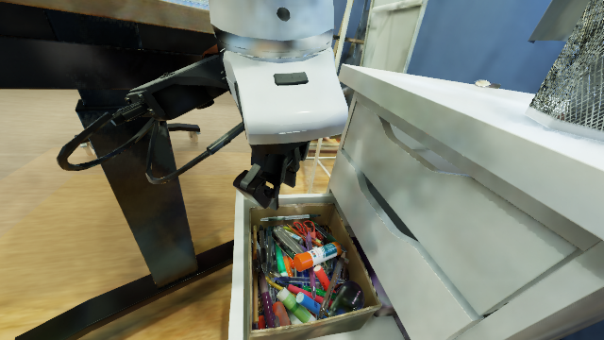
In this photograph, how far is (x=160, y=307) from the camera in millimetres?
632

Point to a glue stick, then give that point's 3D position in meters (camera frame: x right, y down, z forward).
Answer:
(330,249), at (0.056, 0.156, 0.394)

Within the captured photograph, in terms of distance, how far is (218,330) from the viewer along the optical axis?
0.608 meters

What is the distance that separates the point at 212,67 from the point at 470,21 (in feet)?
3.975

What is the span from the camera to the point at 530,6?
0.696 meters

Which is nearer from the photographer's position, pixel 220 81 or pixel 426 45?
pixel 220 81

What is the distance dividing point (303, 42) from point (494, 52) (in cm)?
108.5

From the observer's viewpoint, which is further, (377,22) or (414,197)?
(377,22)

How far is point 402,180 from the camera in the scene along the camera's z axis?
0.274 m

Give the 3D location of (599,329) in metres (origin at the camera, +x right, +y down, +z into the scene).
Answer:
(0.828, 0.442, 0.561)

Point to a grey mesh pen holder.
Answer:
(556, 122)

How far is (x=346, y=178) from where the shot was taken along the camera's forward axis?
0.408 m

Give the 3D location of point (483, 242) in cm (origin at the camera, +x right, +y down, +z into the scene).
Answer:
(16.3, 6.5, 18.1)

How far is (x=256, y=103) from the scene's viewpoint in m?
0.114

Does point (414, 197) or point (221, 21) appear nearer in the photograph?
point (221, 21)

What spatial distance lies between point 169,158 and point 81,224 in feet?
2.704

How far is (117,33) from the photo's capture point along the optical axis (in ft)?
0.867

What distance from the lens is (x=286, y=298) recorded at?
0.327 metres

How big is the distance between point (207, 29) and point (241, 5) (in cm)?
24.5
